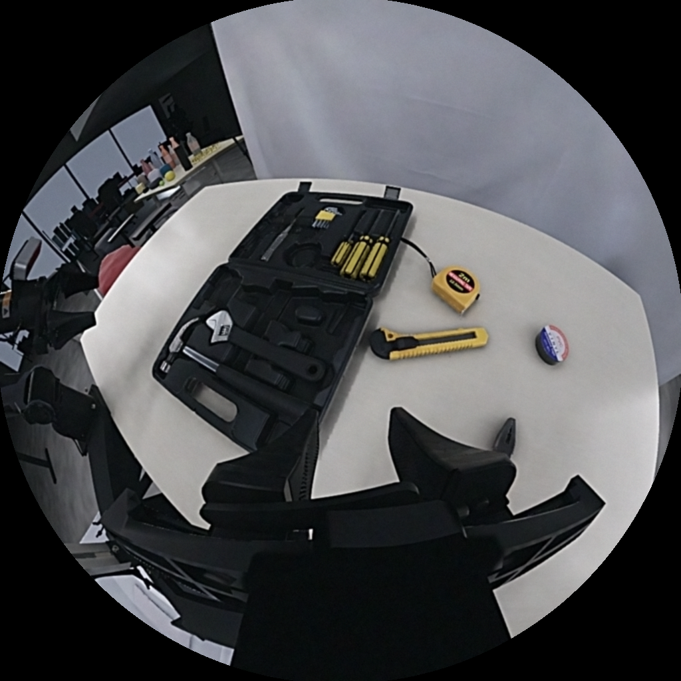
Tell me the distance between the camera and the spot at (561, 305). (in m) -> 0.256 metres
Give me the range from the camera to the yellow tape measure at (460, 287). (in m) -> 0.269 metres
I want to know how far the spot at (177, 169) is from the camera. (in m) -> 1.098 metres
How far into the scene is the yellow utility knife at (394, 346), counting from the camera in m? -> 0.262 metres
